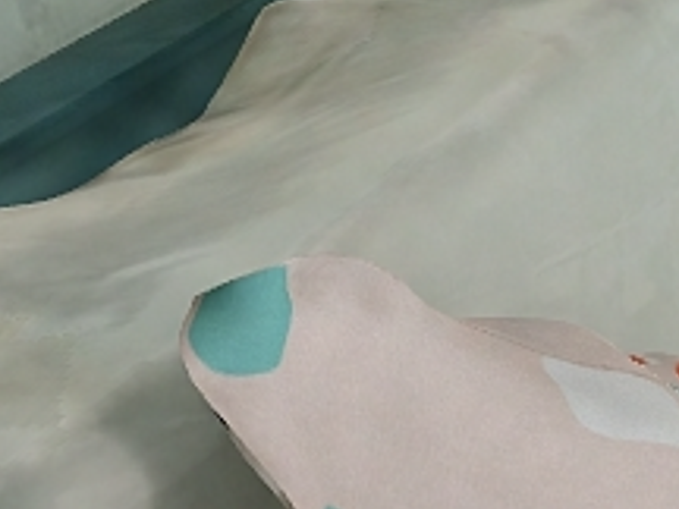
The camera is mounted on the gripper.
- depth of the spot at pixel x=190, y=117
In cm, please. Leave out the unit.
= 63.8
- Nearer to camera: the spot at pixel x=498, y=58, or the spot at pixel x=290, y=428?
= spot at pixel x=290, y=428
- Is the spot at pixel x=111, y=498 or is the spot at pixel x=319, y=92 the farther one from the camera?
= spot at pixel x=319, y=92
- For this image, determine the depth of the spot at pixel x=422, y=227. In cm, please. Leave out the unit.
= 43.8
- how far away is the spot at pixel x=485, y=425 from the camera in this shot
In cm, please. Leave out the unit.
= 30.9
- how far the spot at pixel x=422, y=227 from the spot at pixel x=485, y=425
In cm, please. Leave out the unit.
= 14.1
- Please give distance of the spot at pixel x=111, y=498 from the spot at pixel x=190, y=117. In cm, please. Leave out the unit.
= 33.6
